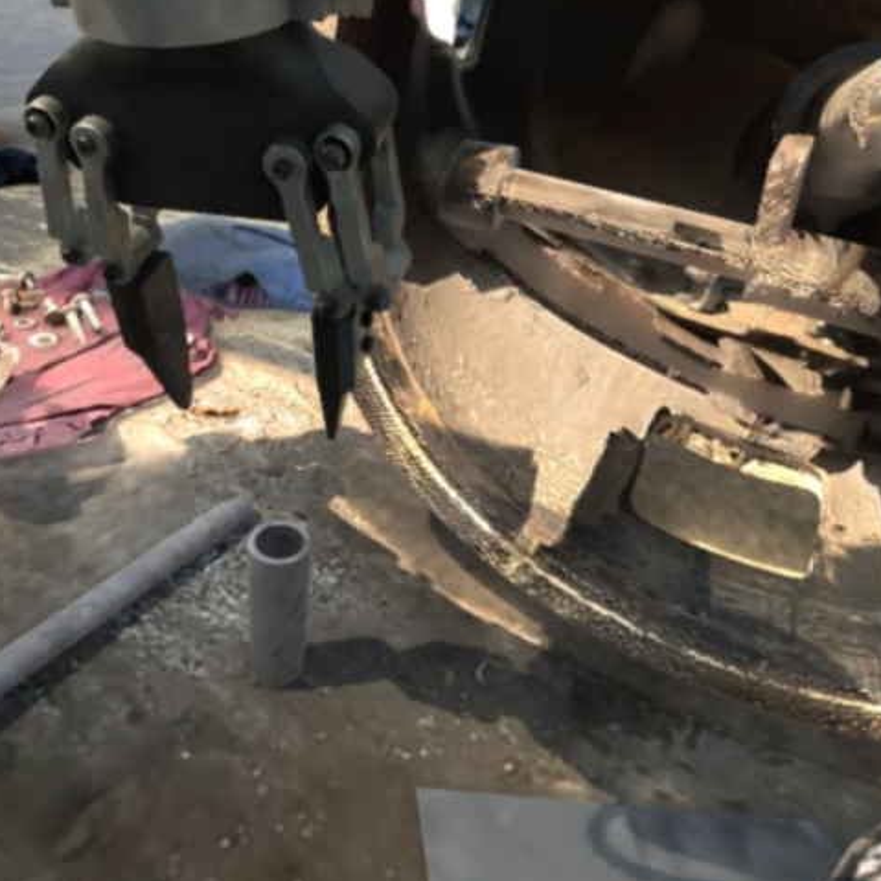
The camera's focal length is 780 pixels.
<question>width of the grey hollow cylinder (centimetres)? Reply in plain English.</question>
<answer>roughly 2.6 centimeters</answer>
